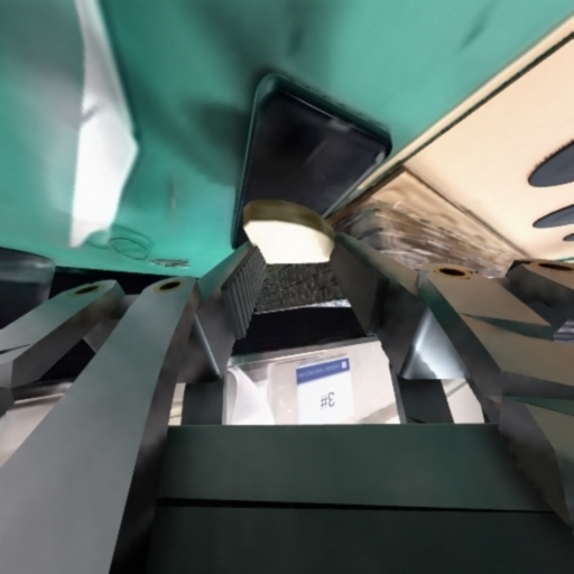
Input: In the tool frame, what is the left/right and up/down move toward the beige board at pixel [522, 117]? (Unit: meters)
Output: Move the gripper 0.112 meters right and 0.066 meters up.
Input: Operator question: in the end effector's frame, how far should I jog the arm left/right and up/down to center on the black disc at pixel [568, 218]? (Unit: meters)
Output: To line the gripper up with the black disc at pixel [568, 218] in its own frame, it should move 0.277 meters right and 0.012 meters up.
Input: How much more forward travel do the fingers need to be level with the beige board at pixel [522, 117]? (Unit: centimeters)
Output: 1.3 centimeters ahead.
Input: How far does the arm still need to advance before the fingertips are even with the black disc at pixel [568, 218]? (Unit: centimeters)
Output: Around 8.5 centimeters forward.
